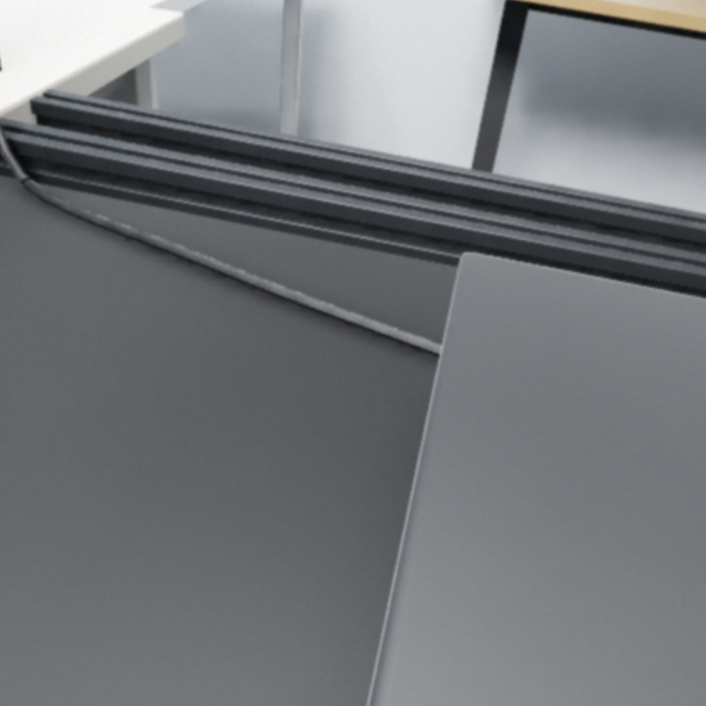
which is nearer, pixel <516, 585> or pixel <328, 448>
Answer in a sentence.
Of pixel <516, 585> and pixel <328, 448>, the lower depth value goes to pixel <516, 585>.

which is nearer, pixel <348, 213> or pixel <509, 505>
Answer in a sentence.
Of pixel <348, 213> and pixel <509, 505>, the lower depth value goes to pixel <509, 505>.

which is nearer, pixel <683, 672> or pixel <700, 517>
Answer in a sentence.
Of pixel <683, 672> and pixel <700, 517>, the lower depth value goes to pixel <683, 672>.

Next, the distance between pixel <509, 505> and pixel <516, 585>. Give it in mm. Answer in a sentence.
The distance from pixel <509, 505> to pixel <516, 585> is 24 mm.

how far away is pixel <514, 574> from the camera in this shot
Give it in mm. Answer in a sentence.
By my estimate, pixel <514, 574> is 158 mm from the camera.

